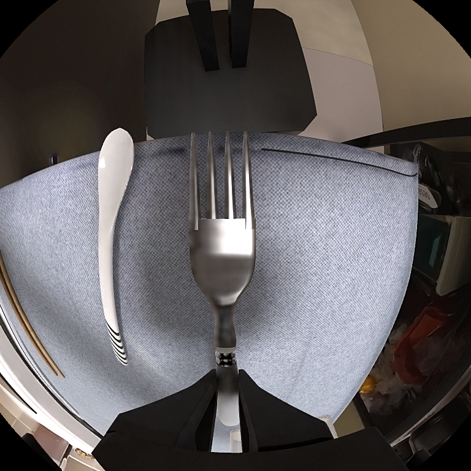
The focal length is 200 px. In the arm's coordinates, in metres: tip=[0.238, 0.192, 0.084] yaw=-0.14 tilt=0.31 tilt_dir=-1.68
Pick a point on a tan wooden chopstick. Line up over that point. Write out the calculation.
Tan wooden chopstick: at (34, 334)
Going straight down, the gripper lands at: (229, 337)
Error right in the picture ≈ -0.247 m
Error up in the picture ≈ -0.050 m
Picture right, in the arm's axes = (cos(yaw), sin(yaw)) = (cos(-0.14), sin(-0.14)) = (0.990, -0.140)
Picture up, in the arm's axes = (-sin(yaw), cos(yaw)) = (0.140, 0.990)
Move = error right · picture right + error up · picture up = -0.247 · (0.990, -0.140) + (-0.050) · (0.140, 0.990) = (-0.252, -0.015) m
Target = tip + move = (0.238, 0.192) + (-0.252, -0.015) = (-0.014, 0.177) m
Distance to move = √((-0.252)² + (-0.015)²) = 0.252 m
Lined up to begin with (within 0.02 m)? 0.252 ≥ 0.02, so no
